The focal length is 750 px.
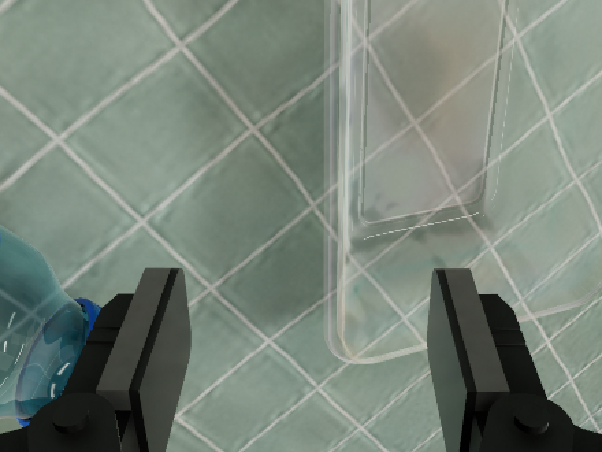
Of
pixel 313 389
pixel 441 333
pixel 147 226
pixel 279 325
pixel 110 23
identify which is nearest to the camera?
pixel 441 333

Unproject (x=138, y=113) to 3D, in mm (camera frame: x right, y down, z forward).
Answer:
(-50, -35, 234)

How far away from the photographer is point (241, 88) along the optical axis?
0.795ft

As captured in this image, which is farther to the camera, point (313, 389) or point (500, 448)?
point (313, 389)

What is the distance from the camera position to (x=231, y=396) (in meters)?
0.304

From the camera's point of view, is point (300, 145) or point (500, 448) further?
point (300, 145)

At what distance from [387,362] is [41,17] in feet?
0.652

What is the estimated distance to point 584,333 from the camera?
37.0 centimetres

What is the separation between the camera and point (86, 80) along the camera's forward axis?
0.224 metres

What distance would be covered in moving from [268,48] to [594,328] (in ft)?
0.760

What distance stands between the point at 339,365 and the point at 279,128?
0.114 metres

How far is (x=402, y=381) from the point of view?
0.337 meters

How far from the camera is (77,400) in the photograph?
0.112 m

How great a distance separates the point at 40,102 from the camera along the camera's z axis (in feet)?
0.728

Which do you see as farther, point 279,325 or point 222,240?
point 279,325

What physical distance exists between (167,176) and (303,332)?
0.300 ft

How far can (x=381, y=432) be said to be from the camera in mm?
349

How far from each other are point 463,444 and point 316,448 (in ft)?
0.752

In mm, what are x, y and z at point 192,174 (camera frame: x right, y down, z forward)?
(-36, -17, 251)

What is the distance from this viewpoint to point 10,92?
0.218 m

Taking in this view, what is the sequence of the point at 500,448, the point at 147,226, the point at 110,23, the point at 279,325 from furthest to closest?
the point at 279,325, the point at 147,226, the point at 110,23, the point at 500,448

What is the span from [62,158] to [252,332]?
102 millimetres

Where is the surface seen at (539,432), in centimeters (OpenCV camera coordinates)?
(3.3, 2.9, 10.4)
